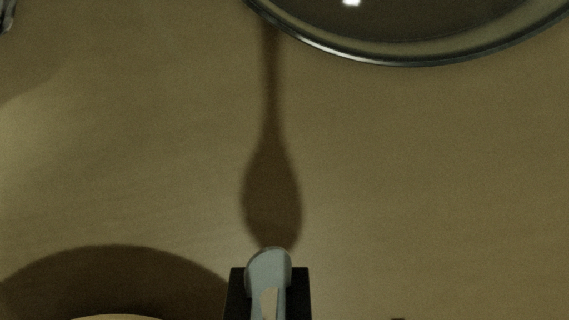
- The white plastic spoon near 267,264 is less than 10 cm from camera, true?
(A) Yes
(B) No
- (B) No
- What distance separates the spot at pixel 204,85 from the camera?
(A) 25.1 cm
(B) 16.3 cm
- (A) 25.1 cm
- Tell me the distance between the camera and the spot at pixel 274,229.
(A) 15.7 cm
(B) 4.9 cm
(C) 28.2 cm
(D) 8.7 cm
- (C) 28.2 cm
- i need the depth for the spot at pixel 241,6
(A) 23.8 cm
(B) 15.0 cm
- (A) 23.8 cm
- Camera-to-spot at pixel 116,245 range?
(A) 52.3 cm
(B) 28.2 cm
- (B) 28.2 cm
